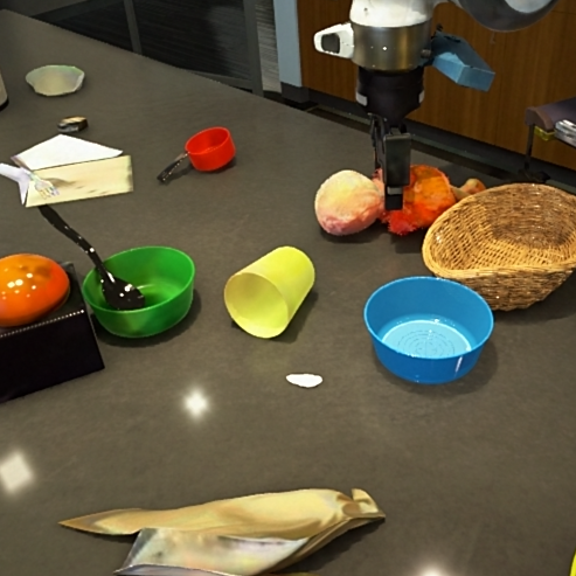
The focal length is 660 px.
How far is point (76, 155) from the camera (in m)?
1.089
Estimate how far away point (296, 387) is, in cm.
61.6
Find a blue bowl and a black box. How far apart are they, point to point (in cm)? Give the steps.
Blue bowl: at (438, 339), depth ~ 65.5 cm
Black box: at (21, 339), depth ~ 59.8 cm
Difference in the image plane ~ 39.3 cm
Depth difference = 65.5 - 59.8 = 5.7 cm
Total distance = sqrt(difference in the image plane**2 + depth difference**2) = sqrt(39.3**2 + 5.7**2) = 39.7 cm
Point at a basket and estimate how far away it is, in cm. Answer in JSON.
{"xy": [560, 203], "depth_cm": 78.7}
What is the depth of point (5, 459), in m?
0.566
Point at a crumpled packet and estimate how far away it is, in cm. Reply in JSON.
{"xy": [300, 520], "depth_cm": 47.2}
